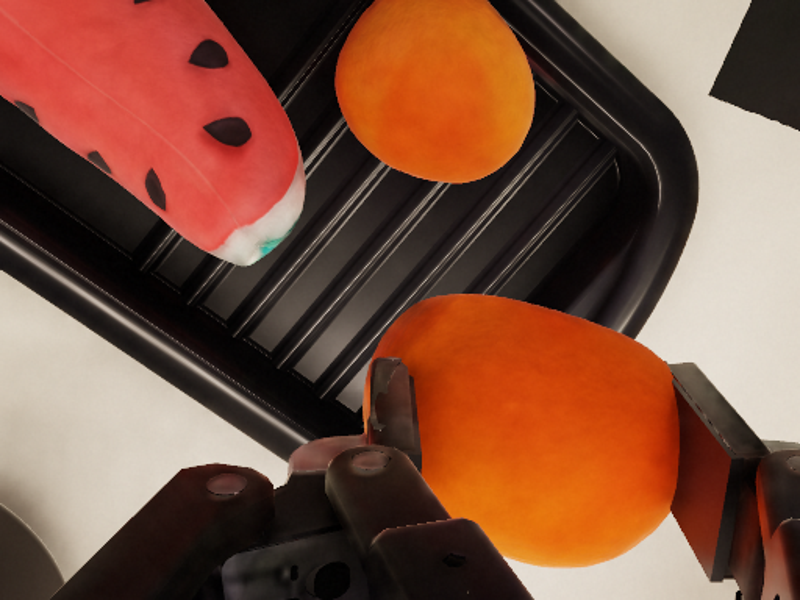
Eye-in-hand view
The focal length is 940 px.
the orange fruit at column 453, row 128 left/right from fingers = 0.8cm to the left
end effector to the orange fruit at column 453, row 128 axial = 8.1cm
